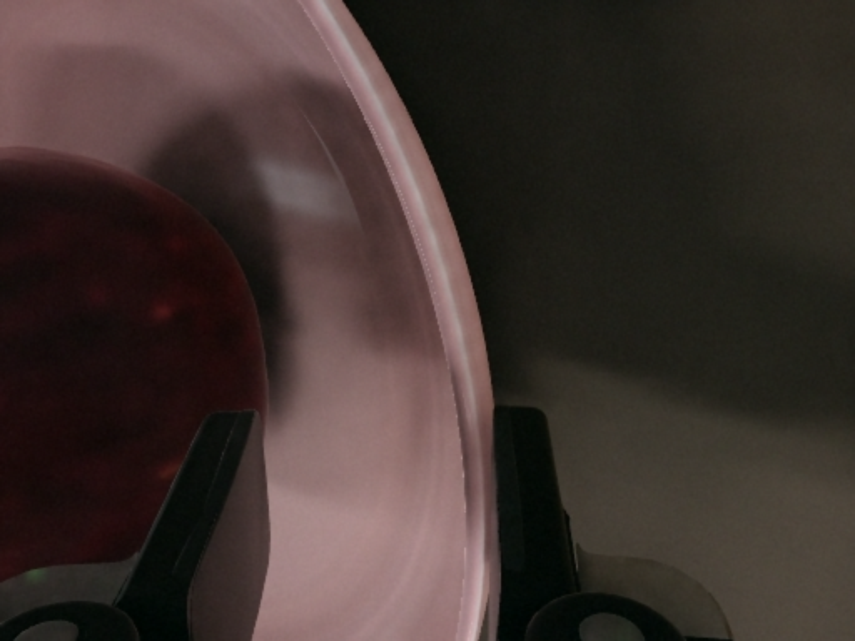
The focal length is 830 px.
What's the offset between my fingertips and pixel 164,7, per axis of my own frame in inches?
Left 1.6 inches, up 2.2 inches, forward 2.5 inches
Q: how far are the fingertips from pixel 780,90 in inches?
2.6 inches
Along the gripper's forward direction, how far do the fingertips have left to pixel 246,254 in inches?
2.1 inches
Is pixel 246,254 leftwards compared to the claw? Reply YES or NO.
YES
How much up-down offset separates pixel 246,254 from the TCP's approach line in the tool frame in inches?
Up 0.5 inches
